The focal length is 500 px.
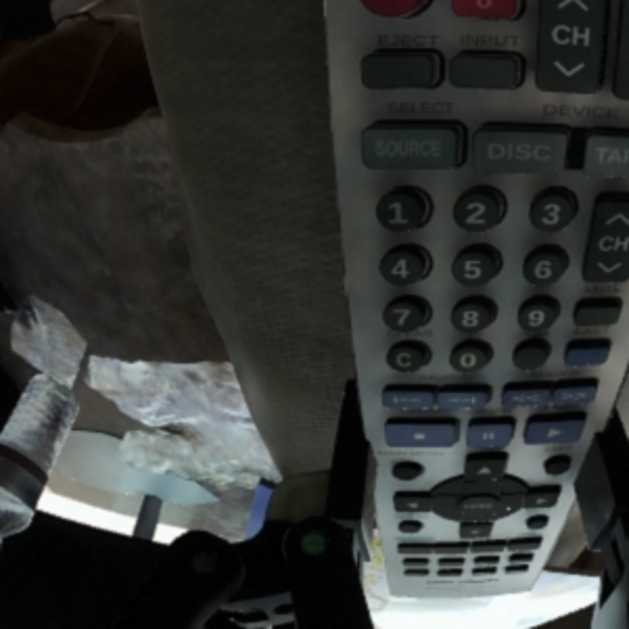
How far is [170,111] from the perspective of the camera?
5.20 inches

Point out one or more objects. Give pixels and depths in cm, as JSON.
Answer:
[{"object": "silver remote control", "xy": [437, 7], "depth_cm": 4.8}, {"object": "water bottle", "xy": [17, 460], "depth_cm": 41.6}]

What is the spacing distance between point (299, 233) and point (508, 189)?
0.07 meters

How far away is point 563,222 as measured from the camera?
60 millimetres

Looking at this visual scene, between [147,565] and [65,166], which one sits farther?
[147,565]

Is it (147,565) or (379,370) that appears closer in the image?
(379,370)

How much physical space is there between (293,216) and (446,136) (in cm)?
7.4

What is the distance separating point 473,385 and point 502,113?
0.157 feet

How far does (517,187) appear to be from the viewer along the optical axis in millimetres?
60

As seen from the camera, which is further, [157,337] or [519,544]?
[157,337]

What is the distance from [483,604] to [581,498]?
0.24 metres

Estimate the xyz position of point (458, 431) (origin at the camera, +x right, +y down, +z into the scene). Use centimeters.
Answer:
(2.7, 2.3, 9.3)

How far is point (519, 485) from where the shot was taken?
0.332 ft

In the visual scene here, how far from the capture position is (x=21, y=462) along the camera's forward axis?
418mm

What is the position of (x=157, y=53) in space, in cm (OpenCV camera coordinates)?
(-4.6, -6.8, 12.0)

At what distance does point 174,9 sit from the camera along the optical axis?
0.11 m

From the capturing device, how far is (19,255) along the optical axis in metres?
0.37

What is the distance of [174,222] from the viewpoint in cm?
31.5
